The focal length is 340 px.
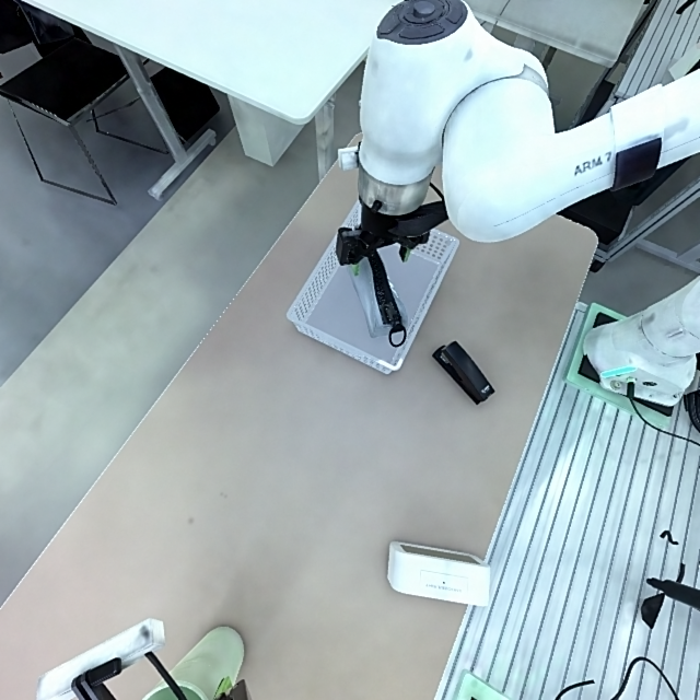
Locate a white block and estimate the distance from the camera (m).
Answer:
(415,571), 0.462 m

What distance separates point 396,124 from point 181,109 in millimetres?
2102

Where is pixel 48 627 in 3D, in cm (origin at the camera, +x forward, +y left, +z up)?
(48.6, 43.4, -39.9)

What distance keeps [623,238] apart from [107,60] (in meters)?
2.493

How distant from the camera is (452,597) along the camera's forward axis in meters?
0.455

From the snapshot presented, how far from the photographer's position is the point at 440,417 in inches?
23.70

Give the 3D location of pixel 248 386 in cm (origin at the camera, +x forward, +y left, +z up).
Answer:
(60.8, 18.2, -6.6)

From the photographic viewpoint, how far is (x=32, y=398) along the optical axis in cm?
145.6

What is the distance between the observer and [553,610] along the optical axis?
632mm

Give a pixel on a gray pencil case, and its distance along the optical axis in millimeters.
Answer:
[373, 299], 574 millimeters

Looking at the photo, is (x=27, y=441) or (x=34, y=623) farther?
(x=27, y=441)

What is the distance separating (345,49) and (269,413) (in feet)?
3.274

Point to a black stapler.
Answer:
[468,382]

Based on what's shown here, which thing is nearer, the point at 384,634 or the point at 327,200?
the point at 384,634

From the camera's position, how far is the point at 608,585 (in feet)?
2.122

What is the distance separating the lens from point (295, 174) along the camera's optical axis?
1.903 metres

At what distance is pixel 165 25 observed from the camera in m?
0.929

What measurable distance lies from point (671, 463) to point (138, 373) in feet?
5.957

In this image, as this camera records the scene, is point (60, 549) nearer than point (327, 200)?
Yes

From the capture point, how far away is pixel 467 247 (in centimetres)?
72.0
